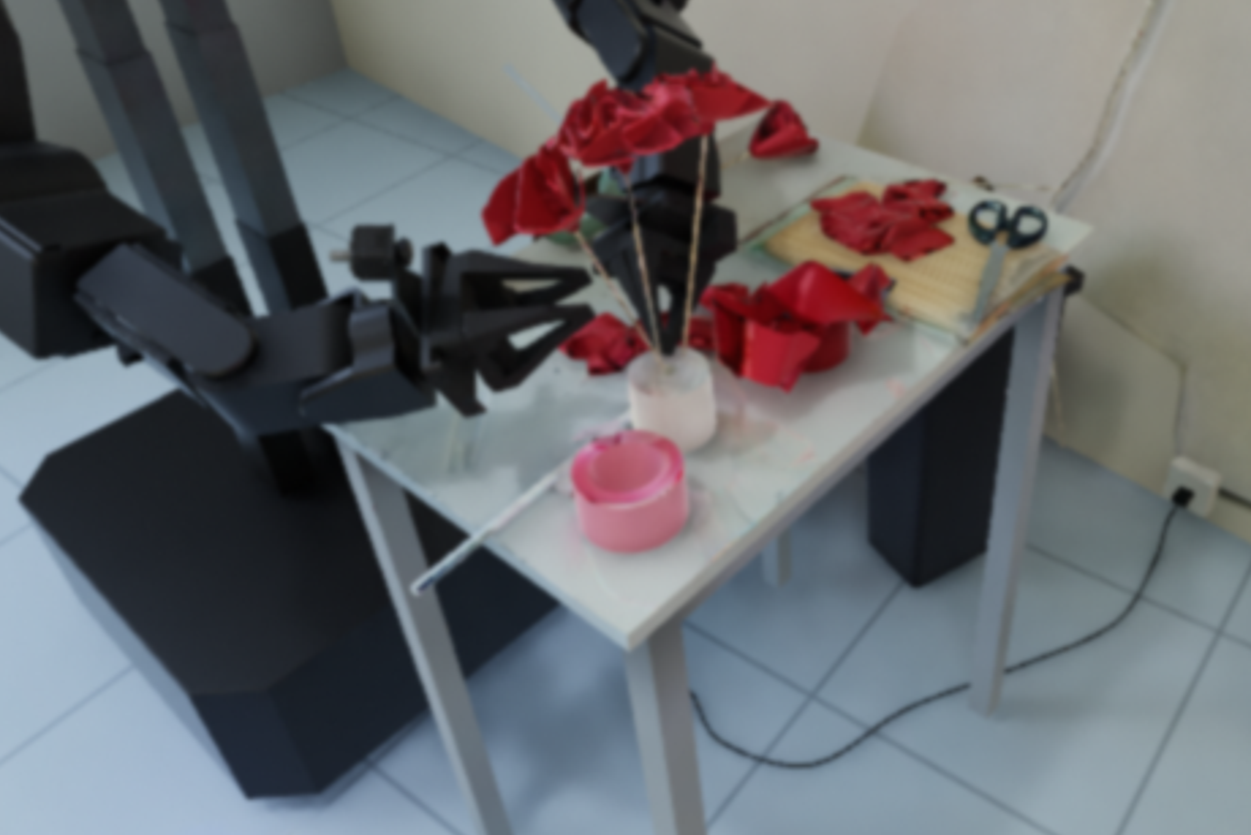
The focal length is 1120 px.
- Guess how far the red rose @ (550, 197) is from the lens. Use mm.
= 663
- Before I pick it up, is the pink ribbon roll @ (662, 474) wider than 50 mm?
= yes
